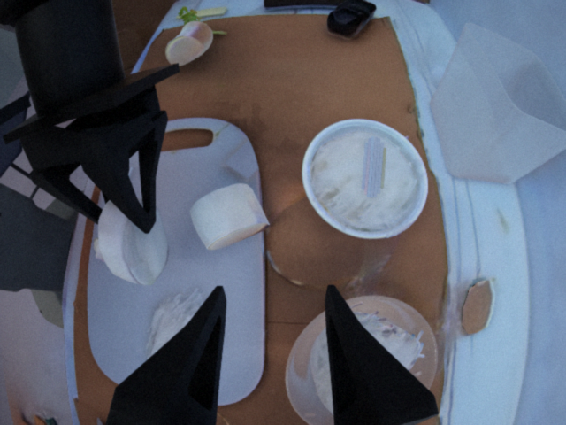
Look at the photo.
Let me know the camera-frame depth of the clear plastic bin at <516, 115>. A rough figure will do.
14 centimetres
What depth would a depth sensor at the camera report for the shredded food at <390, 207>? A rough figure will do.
20 centimetres
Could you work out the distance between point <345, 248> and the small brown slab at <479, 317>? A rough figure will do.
17 centimetres
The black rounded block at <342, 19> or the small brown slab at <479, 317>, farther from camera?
the black rounded block
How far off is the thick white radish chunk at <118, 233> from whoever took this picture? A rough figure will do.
14 centimetres
